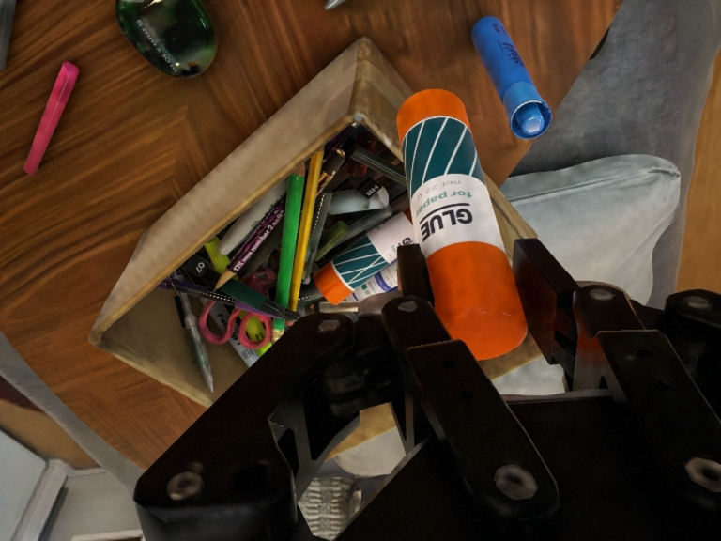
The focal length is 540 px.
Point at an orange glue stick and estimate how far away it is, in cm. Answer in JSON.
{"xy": [438, 131], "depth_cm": 19.1}
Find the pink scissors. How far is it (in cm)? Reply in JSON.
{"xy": [202, 324], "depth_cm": 39.9}
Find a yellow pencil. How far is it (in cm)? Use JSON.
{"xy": [309, 206], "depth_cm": 32.2}
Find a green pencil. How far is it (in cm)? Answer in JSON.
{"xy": [299, 183], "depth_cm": 30.8}
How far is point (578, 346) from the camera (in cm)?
11.8
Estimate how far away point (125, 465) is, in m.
1.570
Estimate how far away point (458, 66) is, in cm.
33.2
